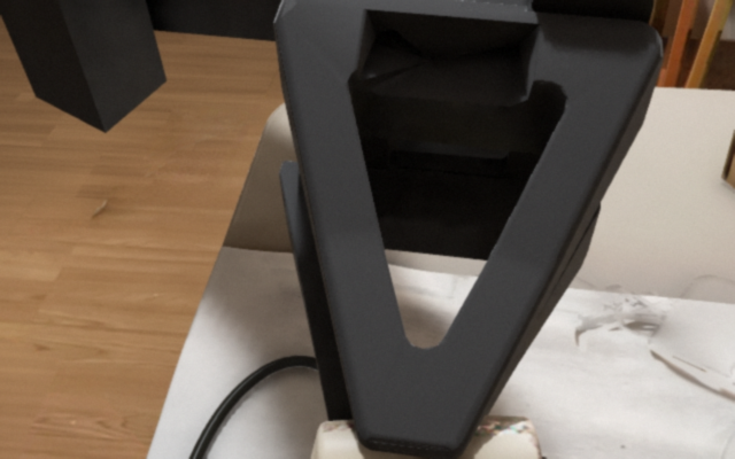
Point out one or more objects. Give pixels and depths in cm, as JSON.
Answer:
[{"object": "black cord", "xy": [248, 382], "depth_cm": 41.5}]

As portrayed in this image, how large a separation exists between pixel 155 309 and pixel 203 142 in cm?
57.5

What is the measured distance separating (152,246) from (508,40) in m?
1.612

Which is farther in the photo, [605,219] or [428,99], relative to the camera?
[605,219]

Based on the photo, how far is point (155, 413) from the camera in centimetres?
135.6

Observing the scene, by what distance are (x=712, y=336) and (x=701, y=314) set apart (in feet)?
0.055

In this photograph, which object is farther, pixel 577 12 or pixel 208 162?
pixel 208 162

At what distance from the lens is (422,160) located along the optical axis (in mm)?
188

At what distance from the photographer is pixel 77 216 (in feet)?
5.822

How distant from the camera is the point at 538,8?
0.491 feet

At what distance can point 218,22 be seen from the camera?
0.210m

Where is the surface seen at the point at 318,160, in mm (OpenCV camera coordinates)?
(-8, -11, 141)

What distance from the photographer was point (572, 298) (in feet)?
1.555

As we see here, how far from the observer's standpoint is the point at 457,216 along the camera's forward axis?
0.580ft

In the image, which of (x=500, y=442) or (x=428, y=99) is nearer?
(x=500, y=442)

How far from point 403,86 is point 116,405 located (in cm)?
131.6

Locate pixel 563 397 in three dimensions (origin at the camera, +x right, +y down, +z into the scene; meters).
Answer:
(0.094, 0.081, 0.416)

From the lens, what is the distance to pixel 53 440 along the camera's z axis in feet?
4.304
